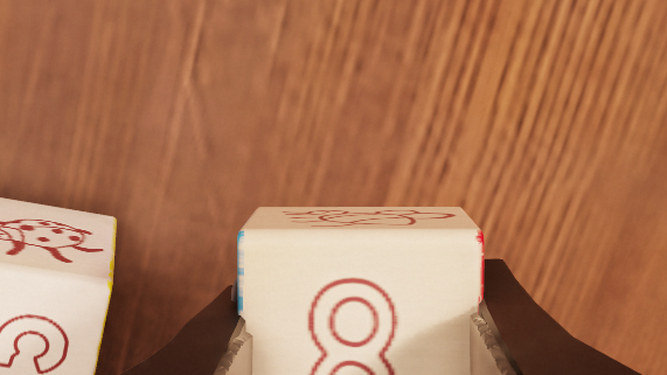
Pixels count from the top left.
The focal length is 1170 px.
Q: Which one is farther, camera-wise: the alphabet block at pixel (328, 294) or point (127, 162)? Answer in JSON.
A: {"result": "point (127, 162)"}
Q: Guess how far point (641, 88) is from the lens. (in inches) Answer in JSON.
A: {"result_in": 9.5}
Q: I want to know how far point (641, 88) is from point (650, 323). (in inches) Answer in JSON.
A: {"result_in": 2.2}
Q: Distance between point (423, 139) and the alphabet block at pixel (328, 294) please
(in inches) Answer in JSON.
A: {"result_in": 3.9}
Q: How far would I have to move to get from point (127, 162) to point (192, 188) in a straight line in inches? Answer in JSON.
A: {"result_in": 0.5}
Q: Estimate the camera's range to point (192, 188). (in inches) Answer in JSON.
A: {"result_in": 9.3}
